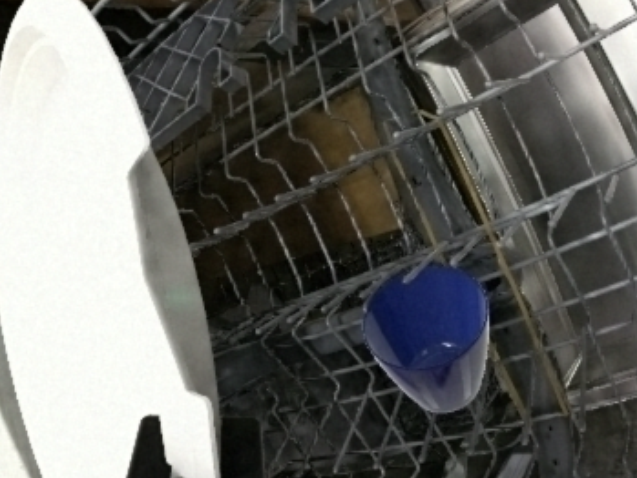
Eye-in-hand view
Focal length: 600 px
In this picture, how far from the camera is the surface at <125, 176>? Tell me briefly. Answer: Approximately 83 mm.
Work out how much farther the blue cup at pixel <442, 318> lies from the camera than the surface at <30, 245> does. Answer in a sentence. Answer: That's about 205 mm.
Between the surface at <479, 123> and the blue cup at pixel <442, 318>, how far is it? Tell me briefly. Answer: Somewhere around 428 mm.
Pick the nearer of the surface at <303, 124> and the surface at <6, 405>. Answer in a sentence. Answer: The surface at <6, 405> is closer.
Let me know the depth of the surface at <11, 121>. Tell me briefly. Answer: Maybe 173 mm.
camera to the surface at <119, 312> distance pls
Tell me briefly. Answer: 141 mm from the camera.
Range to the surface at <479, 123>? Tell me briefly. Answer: About 762 mm.
